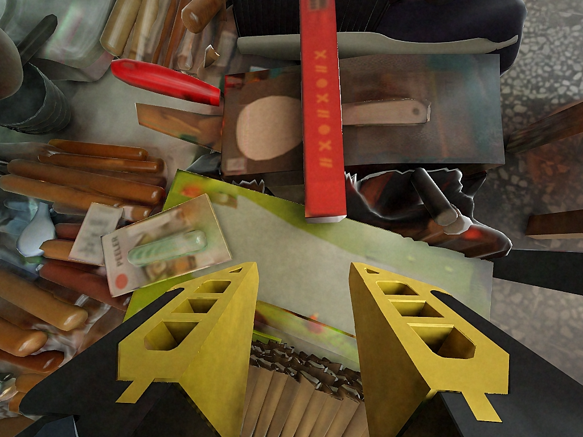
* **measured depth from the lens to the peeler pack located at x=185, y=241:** 178 millimeters
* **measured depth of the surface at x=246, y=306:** 77 millimeters
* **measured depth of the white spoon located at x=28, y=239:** 219 millimeters
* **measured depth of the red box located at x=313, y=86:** 144 millimeters
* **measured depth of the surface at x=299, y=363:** 150 millimeters
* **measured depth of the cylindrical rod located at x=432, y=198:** 154 millimeters
